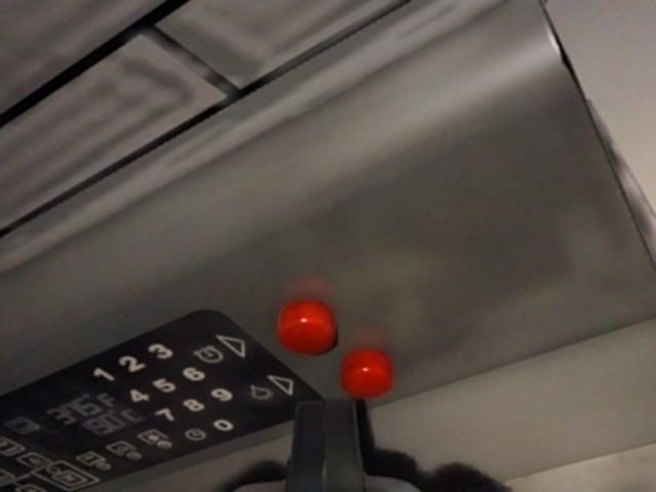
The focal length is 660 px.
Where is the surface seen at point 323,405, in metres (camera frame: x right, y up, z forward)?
(-0.001, -0.034, 0.143)

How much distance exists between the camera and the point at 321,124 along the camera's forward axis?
0.142 meters

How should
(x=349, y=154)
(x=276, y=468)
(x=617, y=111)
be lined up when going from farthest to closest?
(x=617, y=111), (x=276, y=468), (x=349, y=154)

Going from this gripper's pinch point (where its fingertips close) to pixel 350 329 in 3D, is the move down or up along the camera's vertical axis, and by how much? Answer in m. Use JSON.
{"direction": "up", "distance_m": 0.022}

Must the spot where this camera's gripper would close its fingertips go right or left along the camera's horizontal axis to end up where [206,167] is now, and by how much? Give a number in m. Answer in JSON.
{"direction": "left", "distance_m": 0.027}

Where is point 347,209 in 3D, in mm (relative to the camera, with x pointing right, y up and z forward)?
(4, 8, 145)

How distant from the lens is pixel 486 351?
0.598 feet

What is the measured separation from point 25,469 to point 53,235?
110 mm

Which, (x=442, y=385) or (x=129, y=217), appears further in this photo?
(x=442, y=385)

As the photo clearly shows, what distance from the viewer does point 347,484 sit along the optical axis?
0.376ft

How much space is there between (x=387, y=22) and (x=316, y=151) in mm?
31

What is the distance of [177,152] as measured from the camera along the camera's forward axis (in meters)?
0.149

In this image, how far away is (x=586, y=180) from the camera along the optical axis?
139 millimetres

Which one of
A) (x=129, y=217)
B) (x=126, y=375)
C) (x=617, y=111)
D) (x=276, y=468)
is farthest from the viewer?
(x=617, y=111)

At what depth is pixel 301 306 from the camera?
164mm

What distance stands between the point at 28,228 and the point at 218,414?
0.082 metres

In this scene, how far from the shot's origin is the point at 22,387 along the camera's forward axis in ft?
0.644

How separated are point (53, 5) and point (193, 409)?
13.3 centimetres

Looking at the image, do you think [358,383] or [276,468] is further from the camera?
[276,468]

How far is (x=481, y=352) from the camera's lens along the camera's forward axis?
0.183 metres

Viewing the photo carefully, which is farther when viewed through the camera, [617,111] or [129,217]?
[617,111]

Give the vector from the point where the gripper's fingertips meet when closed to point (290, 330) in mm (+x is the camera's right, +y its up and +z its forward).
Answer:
(-8, 23, 13)

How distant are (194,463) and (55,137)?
0.448ft

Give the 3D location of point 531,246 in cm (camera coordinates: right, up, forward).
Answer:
(4.7, 0.0, 15.3)

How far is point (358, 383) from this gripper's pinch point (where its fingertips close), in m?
0.032

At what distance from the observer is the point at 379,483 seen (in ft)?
0.395

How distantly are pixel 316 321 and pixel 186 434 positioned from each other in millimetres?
81
